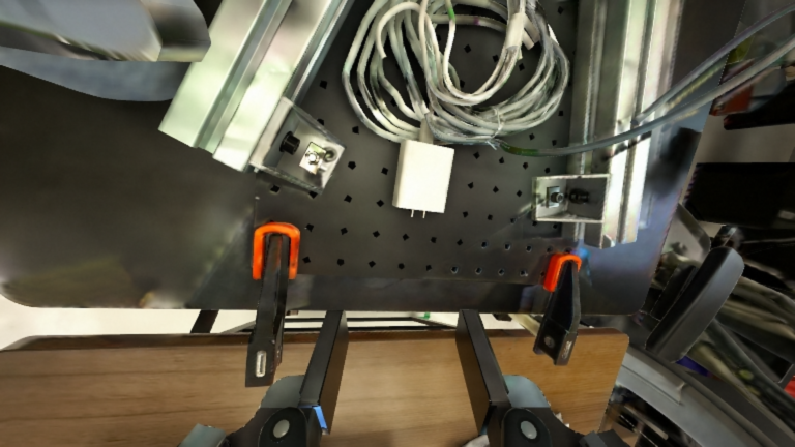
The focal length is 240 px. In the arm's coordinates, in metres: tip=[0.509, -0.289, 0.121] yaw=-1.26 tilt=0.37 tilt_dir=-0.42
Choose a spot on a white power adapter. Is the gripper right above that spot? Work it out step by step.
White power adapter: at (425, 170)
Spot straight below the gripper: (374, 258)
Gap right in the image ≈ 0.035 m
Gap up in the image ≈ 0.071 m
Image right, in the arm's axes = (cos(yaw), sin(yaw)) = (cos(-1.26), sin(-1.26)) = (0.306, -0.952)
Image up, in the arm's axes = (-sin(yaw), cos(yaw)) = (0.952, 0.306)
Move = gap right × image right + gap up × image up = 0.035 × (0.306, -0.952) + 0.071 × (0.952, 0.306) = (0.078, -0.012) m
New position = tip + move = (0.509, -0.289) + (0.078, -0.012) = (0.587, -0.301) m
Length of the move = √(0.078² + (-0.012)²) = 0.079 m
Lined up (within 0.02 m)? 0.079 ≥ 0.02, so no
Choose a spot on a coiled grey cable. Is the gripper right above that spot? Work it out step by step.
Coiled grey cable: at (514, 108)
Spot straight below the gripper: (374, 258)
Gap right in the image ≈ 0.107 m
Gap up in the image ≈ 0.116 m
Image right, in the arm's axes = (cos(yaw), sin(yaw)) = (cos(-1.26), sin(-1.26)) = (0.306, -0.952)
Image up, in the arm's axes = (-sin(yaw), cos(yaw)) = (0.952, 0.306)
Move = gap right × image right + gap up × image up = 0.107 × (0.306, -0.952) + 0.116 × (0.952, 0.306) = (0.143, -0.066) m
New position = tip + move = (0.509, -0.289) + (0.143, -0.066) = (0.652, -0.355) m
Length of the move = √(0.143² + (-0.066)²) = 0.157 m
Lined up (within 0.02 m)? 0.157 ≥ 0.02, so no
